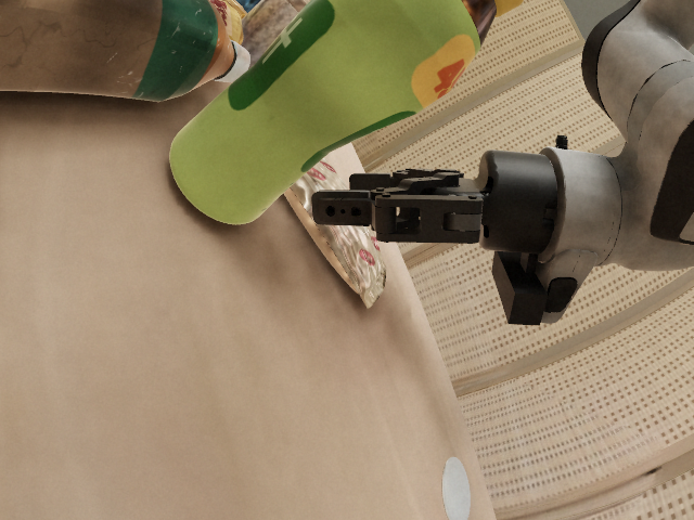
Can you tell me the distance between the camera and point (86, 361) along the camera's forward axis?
7.4cm

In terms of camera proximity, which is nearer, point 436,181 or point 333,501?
point 333,501

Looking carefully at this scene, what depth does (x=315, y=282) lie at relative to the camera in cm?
20.9

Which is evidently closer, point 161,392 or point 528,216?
point 161,392

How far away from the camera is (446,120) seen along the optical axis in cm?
118.4

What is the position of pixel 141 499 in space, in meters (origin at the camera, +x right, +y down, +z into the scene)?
(-0.066, 0.077, 0.065)

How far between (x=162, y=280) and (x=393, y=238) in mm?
117

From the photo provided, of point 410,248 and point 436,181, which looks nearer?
point 436,181

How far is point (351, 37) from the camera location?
0.288 ft

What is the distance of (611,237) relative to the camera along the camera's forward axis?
0.157 metres

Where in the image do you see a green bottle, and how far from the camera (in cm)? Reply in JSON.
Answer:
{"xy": [339, 54], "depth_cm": 9.3}

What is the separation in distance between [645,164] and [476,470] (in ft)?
1.172

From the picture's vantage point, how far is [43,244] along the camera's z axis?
0.074 m

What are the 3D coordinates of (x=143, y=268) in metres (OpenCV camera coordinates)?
(-0.082, 0.003, 0.109)

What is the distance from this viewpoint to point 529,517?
0.350 m

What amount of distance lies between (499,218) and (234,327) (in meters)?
0.166

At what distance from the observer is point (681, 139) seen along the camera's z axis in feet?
0.288
